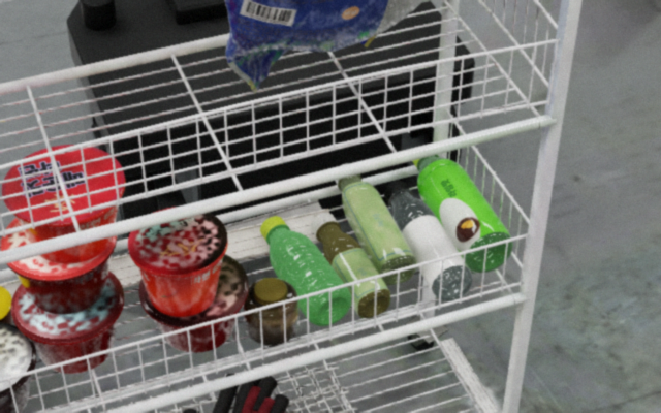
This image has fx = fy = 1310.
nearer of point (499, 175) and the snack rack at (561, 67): snack rack at (561, 67)
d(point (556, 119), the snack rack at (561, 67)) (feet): 0.2
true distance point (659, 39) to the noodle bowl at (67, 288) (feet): 5.2
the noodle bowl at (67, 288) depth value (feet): 4.5
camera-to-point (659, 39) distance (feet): 8.5
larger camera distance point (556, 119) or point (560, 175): point (560, 175)
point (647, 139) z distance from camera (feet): 7.7
